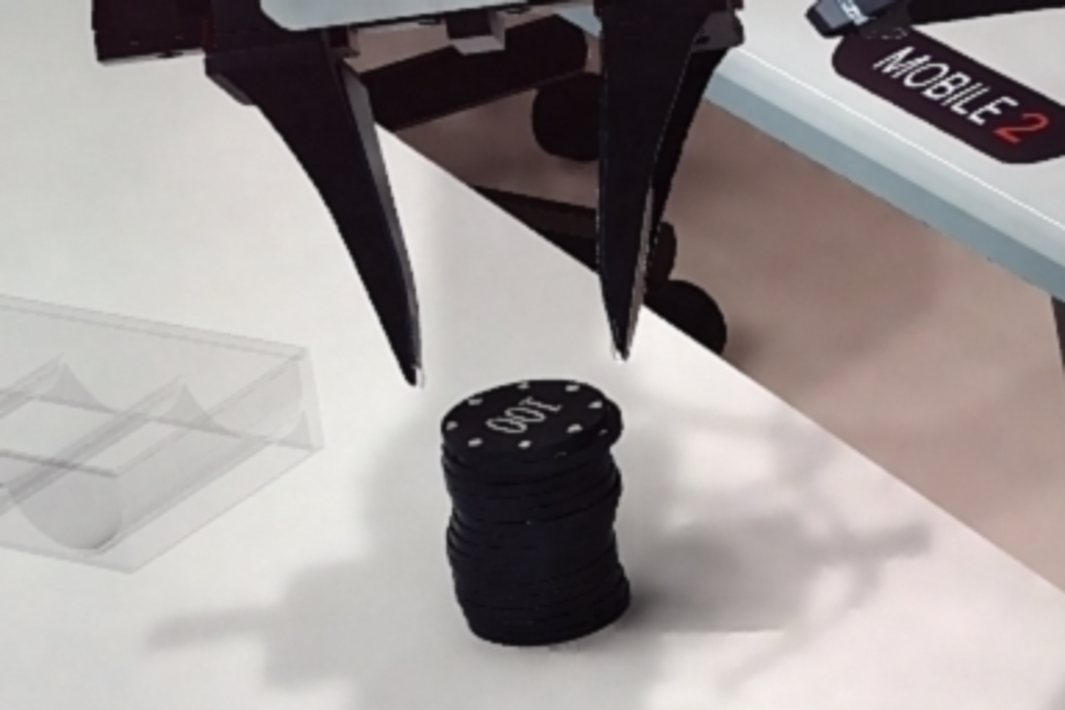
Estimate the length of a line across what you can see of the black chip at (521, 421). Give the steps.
Actual size: about 3.9 cm
Edges: (441, 421), (607, 421)
Size in pixels = 607 - 441 = 166 px
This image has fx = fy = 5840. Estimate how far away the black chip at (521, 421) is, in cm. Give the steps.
Depth = focal length * actual size / size in pixels = 5840 * 3.9 / 166 = 137.2 cm
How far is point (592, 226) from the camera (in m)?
3.285
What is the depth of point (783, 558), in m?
1.362
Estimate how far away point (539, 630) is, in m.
1.334
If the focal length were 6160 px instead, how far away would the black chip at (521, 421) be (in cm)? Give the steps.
Depth = focal length * actual size / size in pixels = 6160 * 3.9 / 166 = 144.7 cm
